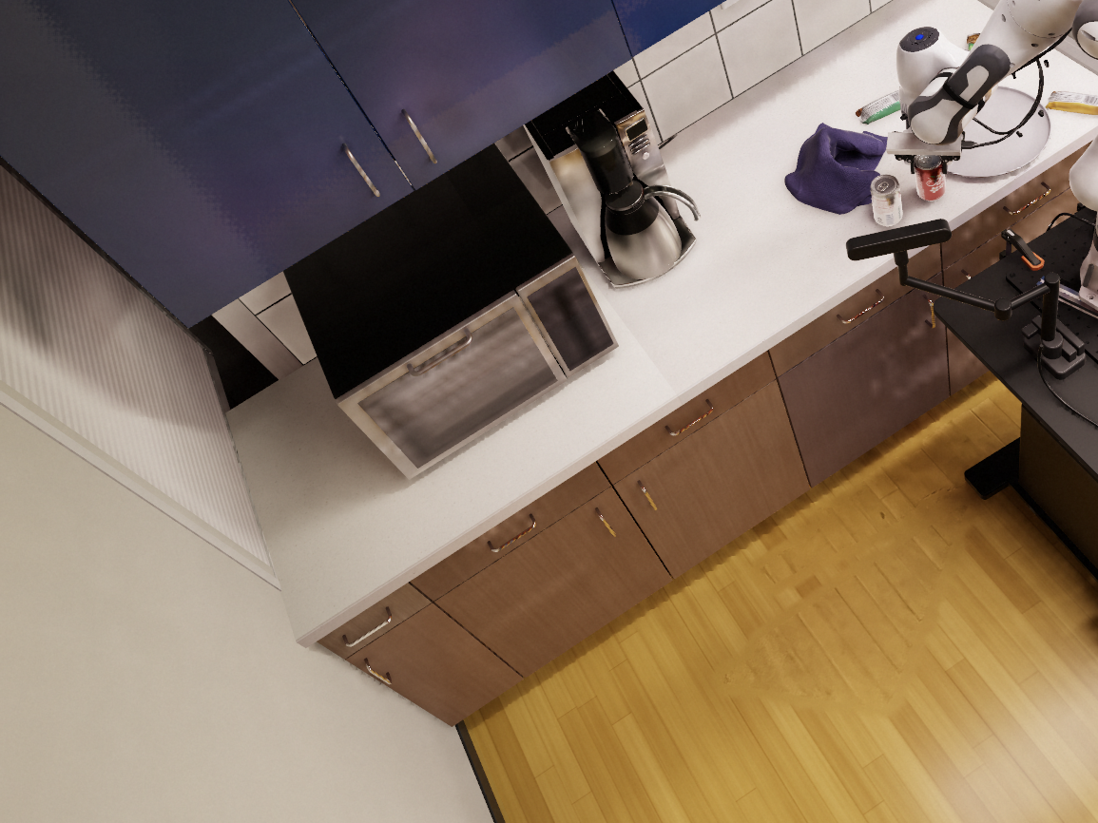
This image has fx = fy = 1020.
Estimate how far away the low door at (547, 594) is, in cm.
231.3
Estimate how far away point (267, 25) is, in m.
1.420
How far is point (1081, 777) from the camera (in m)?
2.182
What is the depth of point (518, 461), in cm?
203.0
